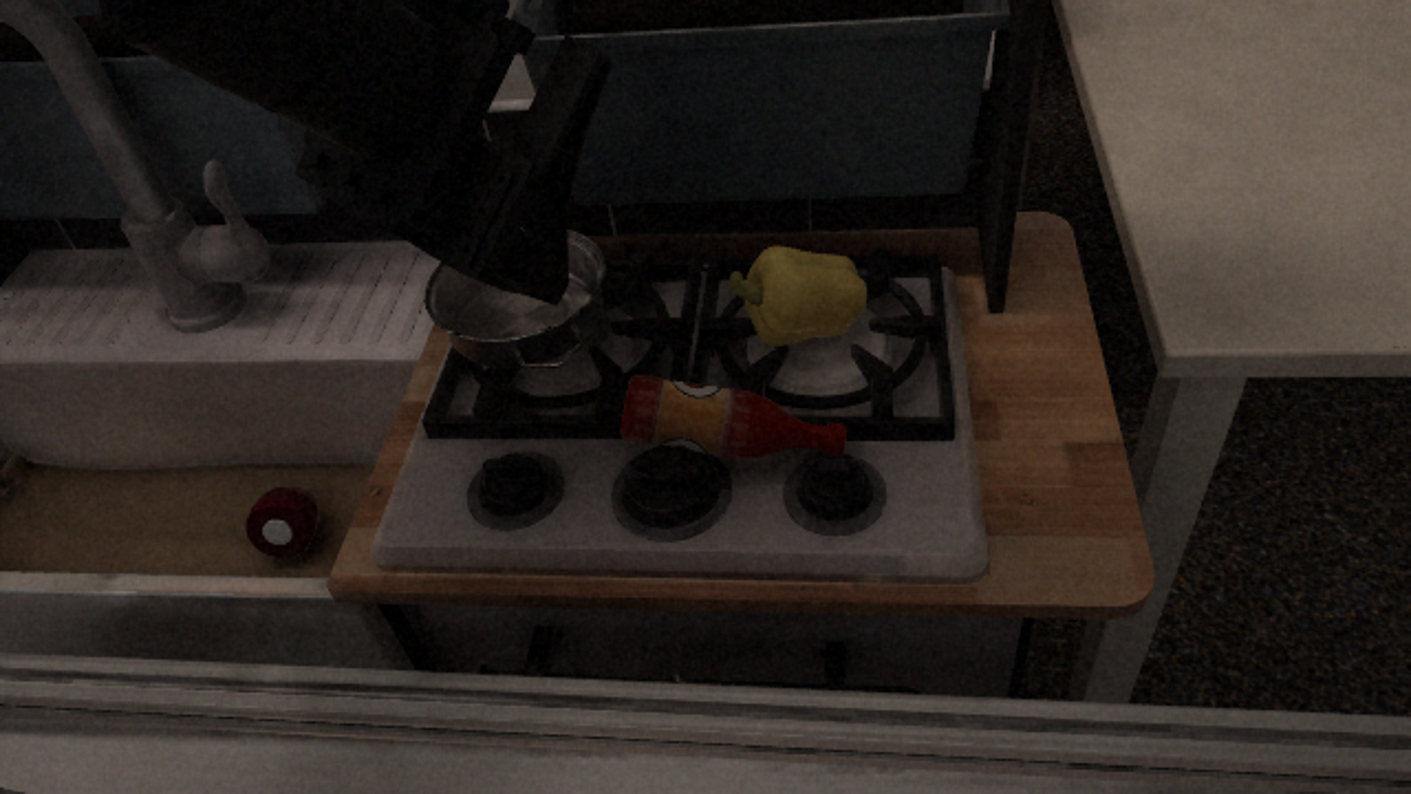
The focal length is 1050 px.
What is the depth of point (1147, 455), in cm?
72.4
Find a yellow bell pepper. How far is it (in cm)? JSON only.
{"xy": [792, 301], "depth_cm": 51.9}
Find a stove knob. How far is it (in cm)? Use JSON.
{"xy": [651, 486], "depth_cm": 49.8}
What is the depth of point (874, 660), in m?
0.53
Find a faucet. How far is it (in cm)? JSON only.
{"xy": [135, 159], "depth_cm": 59.5}
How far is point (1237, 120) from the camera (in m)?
0.77
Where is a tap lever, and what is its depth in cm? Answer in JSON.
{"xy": [223, 250], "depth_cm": 62.4}
